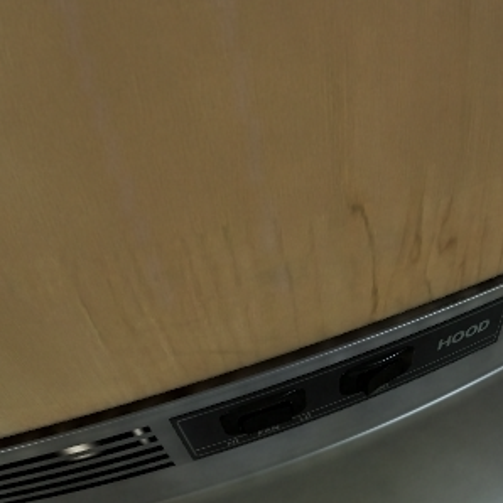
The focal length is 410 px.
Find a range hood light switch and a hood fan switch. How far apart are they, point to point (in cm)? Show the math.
Range hood light switch: at (390, 368), depth ≈ 15.0 cm
Hood fan switch: at (267, 414), depth ≈ 13.9 cm
Offset across the image ≈ 4.8 cm
Depth offset = 15.0 − 13.9 = 1.1 cm
Total distance = √(offset across the image² + depth offset²) = √(4.8² + 1.1²) = 4.9 cm
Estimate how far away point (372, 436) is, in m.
0.178
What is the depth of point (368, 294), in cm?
13.3
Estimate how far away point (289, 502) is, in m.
0.163
